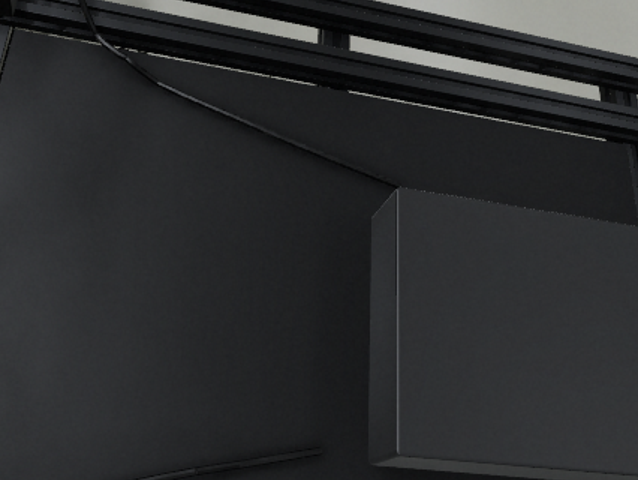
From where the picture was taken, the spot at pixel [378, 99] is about 80.4 cm away.
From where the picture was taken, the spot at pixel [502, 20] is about 189.7 cm away.
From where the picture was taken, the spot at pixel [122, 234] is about 67.9 cm away.
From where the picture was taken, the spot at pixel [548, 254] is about 70.7 cm away.
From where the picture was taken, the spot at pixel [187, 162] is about 72.0 cm away.
